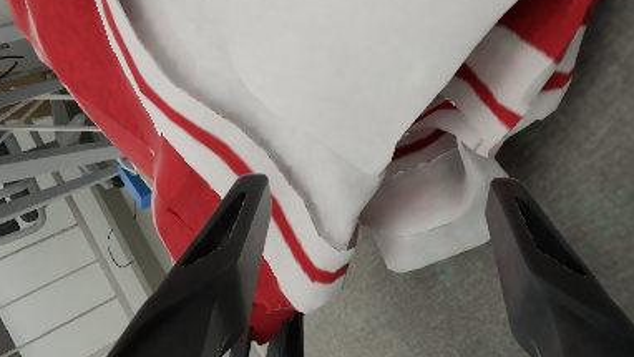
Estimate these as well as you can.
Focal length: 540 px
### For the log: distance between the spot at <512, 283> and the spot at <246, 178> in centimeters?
4.7 cm

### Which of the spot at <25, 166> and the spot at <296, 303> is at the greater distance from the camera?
the spot at <25, 166>

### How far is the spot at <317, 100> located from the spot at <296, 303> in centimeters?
5.5 cm

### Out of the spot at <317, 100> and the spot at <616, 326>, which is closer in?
the spot at <616, 326>

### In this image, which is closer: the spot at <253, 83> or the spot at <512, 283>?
the spot at <512, 283>

